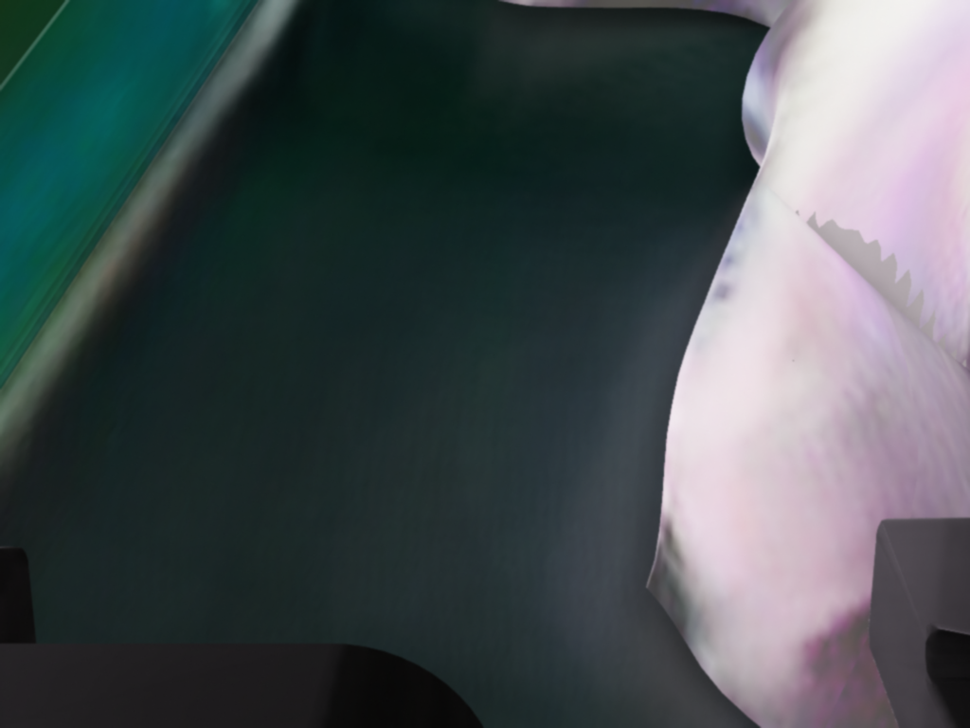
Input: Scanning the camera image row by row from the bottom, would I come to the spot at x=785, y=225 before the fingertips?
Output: no
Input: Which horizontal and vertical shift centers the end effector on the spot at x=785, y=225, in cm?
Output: 6.1 centimeters right and 2.8 centimeters up
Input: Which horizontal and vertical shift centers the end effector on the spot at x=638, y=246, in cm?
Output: 4.2 centimeters right and 1.5 centimeters up
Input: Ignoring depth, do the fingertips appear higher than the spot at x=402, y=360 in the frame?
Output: no
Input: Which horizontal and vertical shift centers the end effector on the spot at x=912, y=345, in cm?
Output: 8.9 centimeters right and 0.3 centimeters up
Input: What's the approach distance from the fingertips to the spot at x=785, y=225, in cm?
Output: 10.4 centimeters
